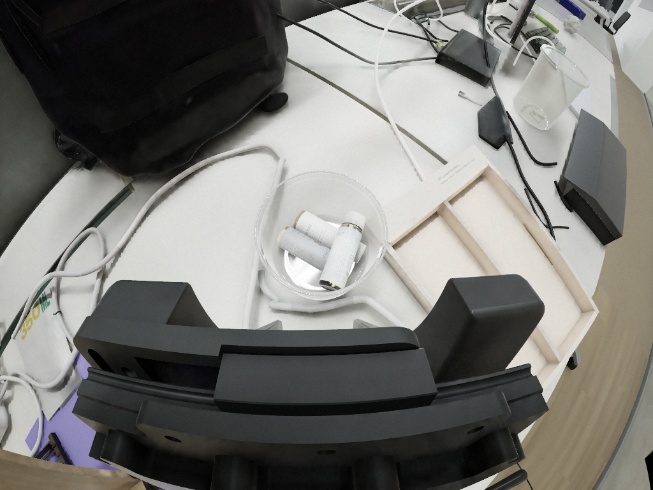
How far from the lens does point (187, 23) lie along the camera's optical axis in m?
0.226

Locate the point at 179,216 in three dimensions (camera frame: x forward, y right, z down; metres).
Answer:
(0.319, -0.181, -0.035)

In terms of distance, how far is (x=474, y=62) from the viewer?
1.409ft

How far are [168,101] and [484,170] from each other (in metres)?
0.389

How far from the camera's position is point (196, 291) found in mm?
288

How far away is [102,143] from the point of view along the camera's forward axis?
0.929 feet

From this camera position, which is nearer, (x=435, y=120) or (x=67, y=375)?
(x=67, y=375)

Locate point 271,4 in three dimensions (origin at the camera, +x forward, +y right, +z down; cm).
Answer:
(31.5, -8.1, -35.9)

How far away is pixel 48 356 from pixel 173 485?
0.428 metres

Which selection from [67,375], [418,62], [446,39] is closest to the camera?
[67,375]

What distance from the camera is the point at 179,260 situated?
0.983ft

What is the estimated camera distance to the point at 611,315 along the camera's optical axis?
0.988m

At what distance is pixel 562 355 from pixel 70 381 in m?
0.603

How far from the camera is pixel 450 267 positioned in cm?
30.0

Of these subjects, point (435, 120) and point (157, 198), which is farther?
point (435, 120)

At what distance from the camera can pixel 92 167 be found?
340mm

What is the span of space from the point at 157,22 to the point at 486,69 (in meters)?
0.552
